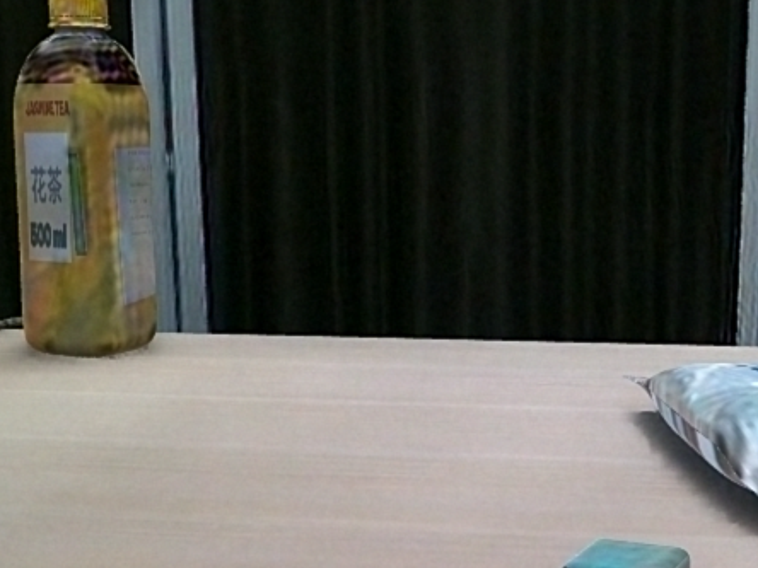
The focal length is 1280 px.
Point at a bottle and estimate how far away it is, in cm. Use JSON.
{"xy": [81, 137], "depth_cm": 68.5}
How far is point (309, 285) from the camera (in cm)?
117.0
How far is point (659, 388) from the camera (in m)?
0.50
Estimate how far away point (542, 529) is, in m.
0.41
